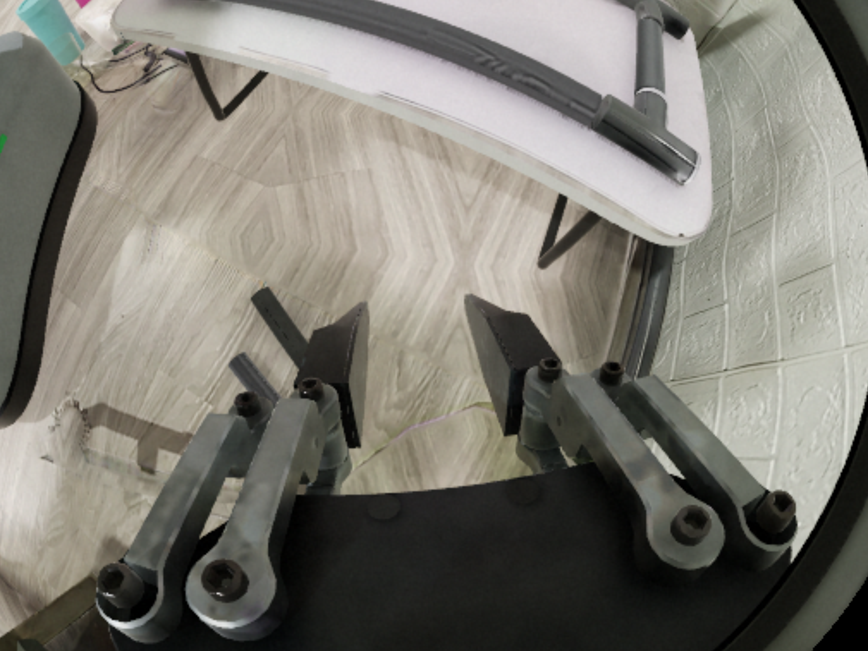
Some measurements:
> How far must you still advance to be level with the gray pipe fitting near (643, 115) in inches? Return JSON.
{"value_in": 4.5}
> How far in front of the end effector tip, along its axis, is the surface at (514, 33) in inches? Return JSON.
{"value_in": 7.6}
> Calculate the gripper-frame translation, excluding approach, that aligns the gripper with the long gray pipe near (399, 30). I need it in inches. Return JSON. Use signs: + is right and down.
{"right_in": -0.1, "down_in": -5.5}
